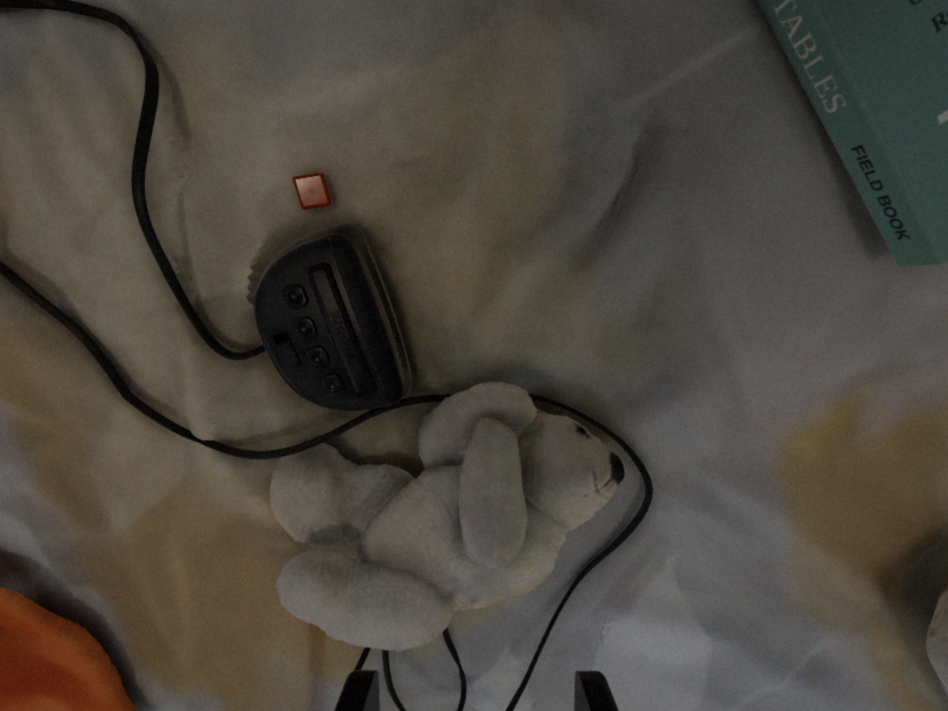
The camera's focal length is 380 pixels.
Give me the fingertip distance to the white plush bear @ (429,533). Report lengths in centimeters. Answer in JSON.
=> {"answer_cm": 10.1}
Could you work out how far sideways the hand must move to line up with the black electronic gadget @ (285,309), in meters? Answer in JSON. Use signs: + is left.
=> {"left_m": 0.093}
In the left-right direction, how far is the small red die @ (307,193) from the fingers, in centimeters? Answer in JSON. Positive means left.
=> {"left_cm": 8.5}
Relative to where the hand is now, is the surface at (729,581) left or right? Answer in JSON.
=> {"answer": "right"}
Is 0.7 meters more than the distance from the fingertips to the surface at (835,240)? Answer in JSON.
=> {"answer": true}
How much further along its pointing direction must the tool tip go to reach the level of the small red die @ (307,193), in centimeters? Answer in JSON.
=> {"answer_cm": 10.8}
